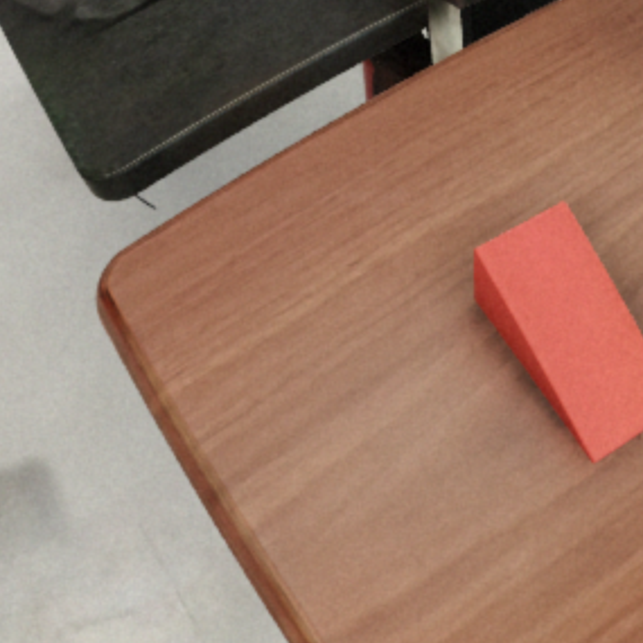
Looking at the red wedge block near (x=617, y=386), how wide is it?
1.3 inches
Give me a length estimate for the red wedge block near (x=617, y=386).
2.5 inches
